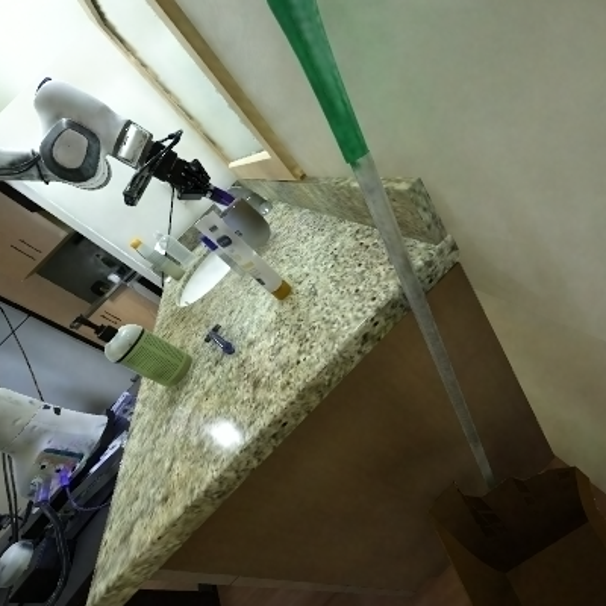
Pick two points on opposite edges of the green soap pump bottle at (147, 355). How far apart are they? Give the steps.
True size: about 6.6 cm
Opposite edges: (139, 373), (157, 336)
Apparent size = sqrt((157 - 139)^2 + (373 - 336)^2) = 41 px
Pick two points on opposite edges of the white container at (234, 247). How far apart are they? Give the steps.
True size: about 14.1 cm
Opposite edges: (203, 218), (277, 288)
Apparent size = sqrt((277 - 203)^2 + (288 - 218)^2) = 102 px
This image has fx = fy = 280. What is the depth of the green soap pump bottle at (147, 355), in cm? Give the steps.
Depth = focal length * true size / apparent size = 280 * 6.6 / 41 = 45.1 cm
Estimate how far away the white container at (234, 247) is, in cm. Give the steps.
Depth = focal length * true size / apparent size = 280 * 14.1 / 102 = 38.7 cm
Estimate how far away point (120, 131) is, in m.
0.576
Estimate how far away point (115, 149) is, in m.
0.588
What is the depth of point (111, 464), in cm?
66.5
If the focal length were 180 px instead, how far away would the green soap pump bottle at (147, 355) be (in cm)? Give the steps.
Depth = focal length * true size / apparent size = 180 * 6.6 / 41 = 29.0 cm
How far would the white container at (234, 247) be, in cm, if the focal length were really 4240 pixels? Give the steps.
Depth = focal length * true size / apparent size = 4240 * 14.1 / 102 = 586.1 cm
